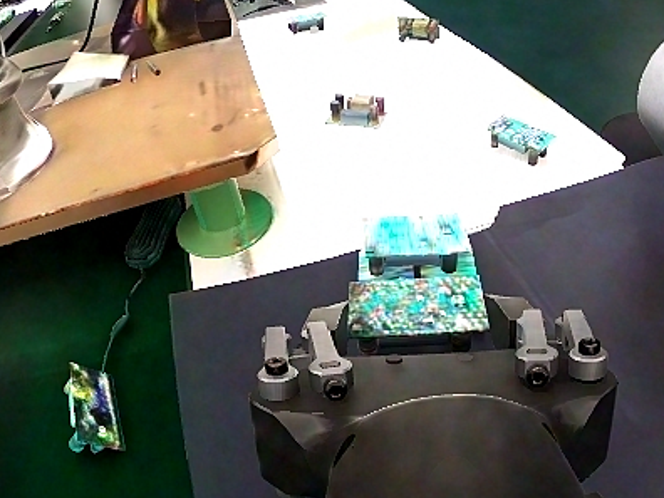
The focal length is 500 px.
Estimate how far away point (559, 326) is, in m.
0.15
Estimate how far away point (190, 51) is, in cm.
50.4
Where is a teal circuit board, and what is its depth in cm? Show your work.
Pixel: (398, 307)
Opposite edges: (349, 320), (485, 312)
Size in pixels = sqrt((485 - 349)^2 + (320 - 312)^2) = 136 px
Real size ≈ 6.0 cm
Distance = focal length * real size / size in pixels = 500 * 6.0 / 136 = 22.1 cm
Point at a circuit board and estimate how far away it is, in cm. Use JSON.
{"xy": [89, 401], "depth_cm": 25.4}
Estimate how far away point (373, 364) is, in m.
0.13
